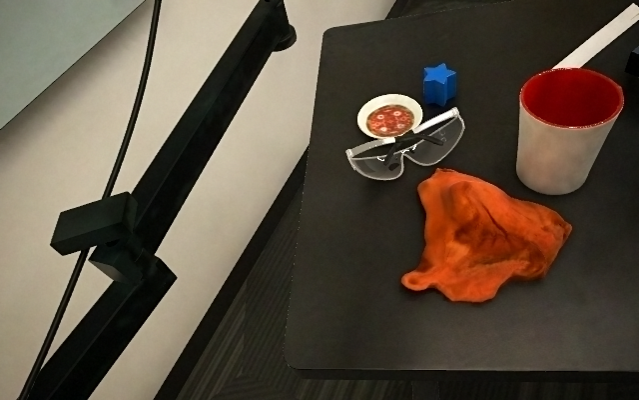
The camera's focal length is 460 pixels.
Measured point to point, the clear safety glasses @ <447, 136> and pixel <244, 218> are 95.3 centimetres apart.
Pixel <93, 318> is at a depth of 27.9 centimetres.
The depth of the white stick @ <601, 37> is 64.5 centimetres.
The clear safety glasses @ <447, 136> sits 57.6 centimetres from the camera.
The orange cloth @ <530, 236> has a depth from the camera of 46.4 centimetres.
Between the blue star block @ <436, 90> and the white stick @ <601, 37>, the distance is 25.1 centimetres.
Looking through the camera, pixel <370, 275> is about 49.6 centimetres away.
